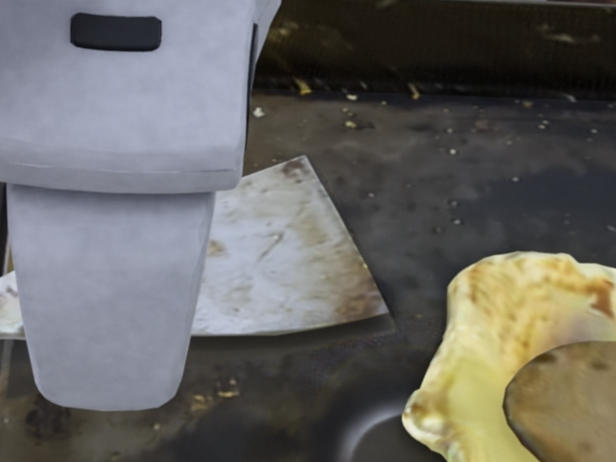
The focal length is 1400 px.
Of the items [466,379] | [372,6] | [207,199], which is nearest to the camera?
[207,199]

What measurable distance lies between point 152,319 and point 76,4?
81mm

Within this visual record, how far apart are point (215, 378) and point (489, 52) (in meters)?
0.209

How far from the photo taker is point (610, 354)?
546mm

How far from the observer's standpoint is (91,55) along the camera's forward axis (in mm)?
332

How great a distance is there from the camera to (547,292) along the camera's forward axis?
1.900ft

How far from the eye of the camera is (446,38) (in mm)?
646

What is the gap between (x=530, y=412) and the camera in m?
0.525

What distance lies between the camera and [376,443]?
1.803 feet

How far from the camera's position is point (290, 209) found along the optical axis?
2.014 feet

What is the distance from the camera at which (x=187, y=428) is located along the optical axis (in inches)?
21.46

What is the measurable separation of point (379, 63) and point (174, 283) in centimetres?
32.6

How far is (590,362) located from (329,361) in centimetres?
10.4

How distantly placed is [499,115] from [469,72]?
25 millimetres

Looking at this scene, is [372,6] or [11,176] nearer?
[11,176]

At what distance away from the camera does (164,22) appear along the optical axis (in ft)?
1.109

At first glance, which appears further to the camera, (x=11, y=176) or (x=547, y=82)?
(x=547, y=82)

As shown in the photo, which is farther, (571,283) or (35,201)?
(571,283)

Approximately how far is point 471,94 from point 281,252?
0.140 m

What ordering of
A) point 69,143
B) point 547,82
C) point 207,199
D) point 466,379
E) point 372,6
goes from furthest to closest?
point 547,82, point 372,6, point 466,379, point 207,199, point 69,143

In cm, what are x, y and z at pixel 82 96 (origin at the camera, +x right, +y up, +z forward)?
(-5.3, 3.1, 32.7)

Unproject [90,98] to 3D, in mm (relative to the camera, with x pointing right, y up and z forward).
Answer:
(-51, 31, 327)

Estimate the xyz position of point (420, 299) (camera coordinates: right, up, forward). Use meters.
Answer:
(0.048, -0.029, 0.596)
